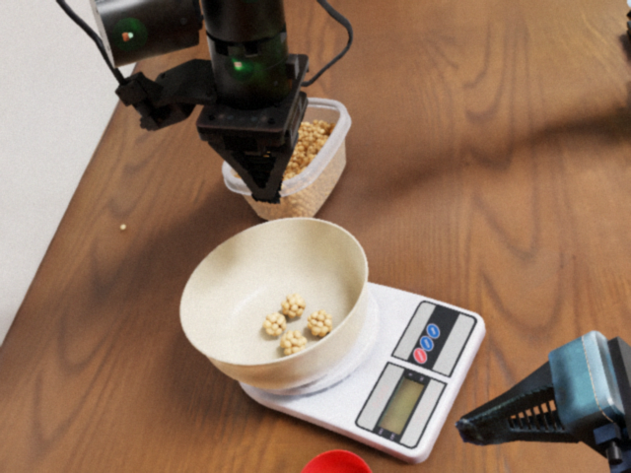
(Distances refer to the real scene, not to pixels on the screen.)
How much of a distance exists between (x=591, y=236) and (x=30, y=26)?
74.1cm

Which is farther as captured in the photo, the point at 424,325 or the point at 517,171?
the point at 517,171

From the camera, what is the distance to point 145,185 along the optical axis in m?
0.982

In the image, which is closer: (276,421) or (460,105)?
(276,421)

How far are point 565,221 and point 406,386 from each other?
0.819 feet

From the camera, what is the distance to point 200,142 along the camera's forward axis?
40.30 inches

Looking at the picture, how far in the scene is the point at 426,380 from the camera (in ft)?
2.056

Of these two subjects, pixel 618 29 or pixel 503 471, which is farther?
pixel 618 29

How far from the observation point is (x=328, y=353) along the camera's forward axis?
593mm

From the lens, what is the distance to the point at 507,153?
2.748ft

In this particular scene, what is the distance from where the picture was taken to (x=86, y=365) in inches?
30.35

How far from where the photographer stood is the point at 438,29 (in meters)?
1.076

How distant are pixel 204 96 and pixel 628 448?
15.01 inches

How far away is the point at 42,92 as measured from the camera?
38.39 inches

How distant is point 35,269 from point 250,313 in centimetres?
35.2

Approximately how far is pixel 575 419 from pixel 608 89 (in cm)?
67.2

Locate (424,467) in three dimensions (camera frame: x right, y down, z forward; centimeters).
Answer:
(8.7, 18.4, 58.9)

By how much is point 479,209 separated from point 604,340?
0.474 metres

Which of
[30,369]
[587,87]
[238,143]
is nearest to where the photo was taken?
[238,143]

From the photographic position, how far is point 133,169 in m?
1.018

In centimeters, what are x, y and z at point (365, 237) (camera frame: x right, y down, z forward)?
(5.4, 0.2, 79.9)

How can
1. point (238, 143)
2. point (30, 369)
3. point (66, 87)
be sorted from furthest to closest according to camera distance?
1. point (66, 87)
2. point (30, 369)
3. point (238, 143)

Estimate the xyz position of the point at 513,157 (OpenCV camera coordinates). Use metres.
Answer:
(0.222, -0.089, 0.830)
